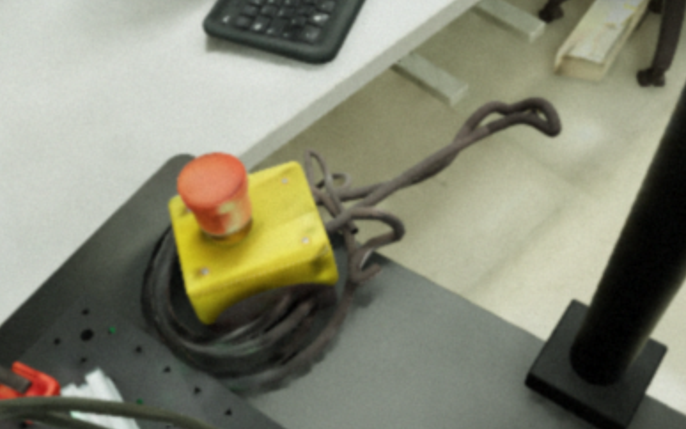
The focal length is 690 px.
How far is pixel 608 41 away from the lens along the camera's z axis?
5.316 ft

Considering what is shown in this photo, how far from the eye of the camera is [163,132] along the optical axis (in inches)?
28.05

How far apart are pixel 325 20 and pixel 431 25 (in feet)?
0.402

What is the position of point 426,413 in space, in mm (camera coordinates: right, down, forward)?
(50, 120, 412)

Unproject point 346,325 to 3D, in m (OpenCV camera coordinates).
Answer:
(0.002, 0.073, 0.451)

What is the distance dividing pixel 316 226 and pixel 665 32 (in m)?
1.428

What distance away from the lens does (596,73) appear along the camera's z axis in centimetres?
163.0

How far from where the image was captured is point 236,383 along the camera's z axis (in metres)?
0.423

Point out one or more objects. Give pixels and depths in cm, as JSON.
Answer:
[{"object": "long cream box", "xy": [576, 57], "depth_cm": 161.1}]

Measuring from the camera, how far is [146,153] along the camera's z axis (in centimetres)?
69.7

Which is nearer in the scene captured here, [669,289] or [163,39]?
[669,289]

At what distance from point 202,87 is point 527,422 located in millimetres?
501

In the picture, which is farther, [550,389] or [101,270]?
[101,270]

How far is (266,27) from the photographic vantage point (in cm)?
75.9

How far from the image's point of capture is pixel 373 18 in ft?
2.578

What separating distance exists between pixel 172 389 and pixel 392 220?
0.176m

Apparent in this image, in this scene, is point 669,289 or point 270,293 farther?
point 270,293

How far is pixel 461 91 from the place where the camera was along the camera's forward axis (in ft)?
5.348
